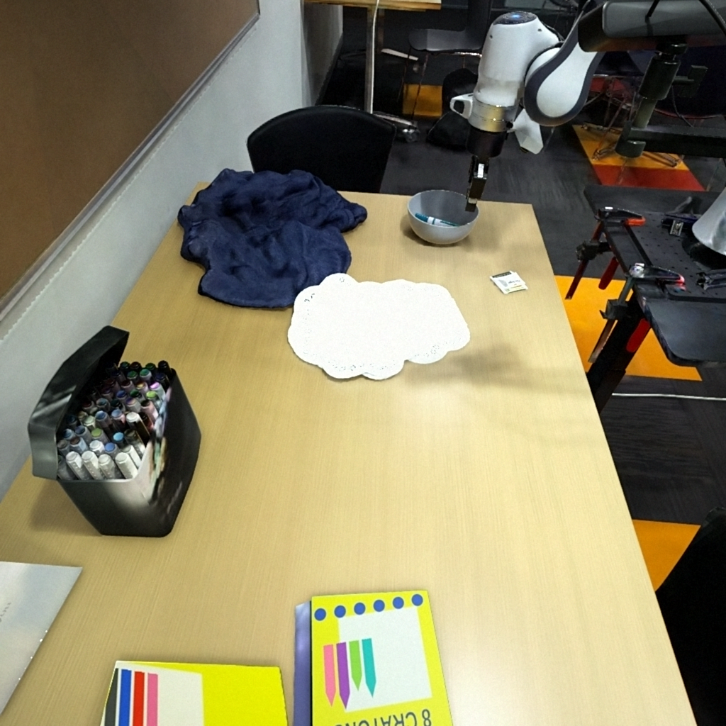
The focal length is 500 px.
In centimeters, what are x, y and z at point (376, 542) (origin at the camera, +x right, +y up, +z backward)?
(1.9, -25.0, -69.1)

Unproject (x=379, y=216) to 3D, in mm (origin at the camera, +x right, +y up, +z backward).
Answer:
(43, 375, -1277)

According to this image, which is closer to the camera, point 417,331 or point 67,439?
point 67,439

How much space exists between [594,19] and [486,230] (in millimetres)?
835

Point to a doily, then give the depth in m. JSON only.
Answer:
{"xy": [389, 321], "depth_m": 0.995}

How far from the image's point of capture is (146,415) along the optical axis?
2.050 ft

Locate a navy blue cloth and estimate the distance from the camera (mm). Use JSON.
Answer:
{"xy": [294, 229], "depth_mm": 1061}

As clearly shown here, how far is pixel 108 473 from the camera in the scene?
58.2cm

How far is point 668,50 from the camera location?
449mm

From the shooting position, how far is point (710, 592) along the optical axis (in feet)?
2.506

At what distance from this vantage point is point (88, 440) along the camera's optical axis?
1.964 ft

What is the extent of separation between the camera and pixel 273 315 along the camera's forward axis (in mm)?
1005

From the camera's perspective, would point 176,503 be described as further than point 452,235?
No

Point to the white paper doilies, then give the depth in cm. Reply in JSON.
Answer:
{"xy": [402, 296], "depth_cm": 105.7}

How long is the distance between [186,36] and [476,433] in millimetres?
1230

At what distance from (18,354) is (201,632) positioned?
51.9 cm

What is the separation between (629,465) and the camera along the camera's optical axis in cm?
166.0

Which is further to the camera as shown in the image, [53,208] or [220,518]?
[53,208]

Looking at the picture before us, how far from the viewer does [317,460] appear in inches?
30.62

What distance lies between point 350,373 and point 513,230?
2.145ft
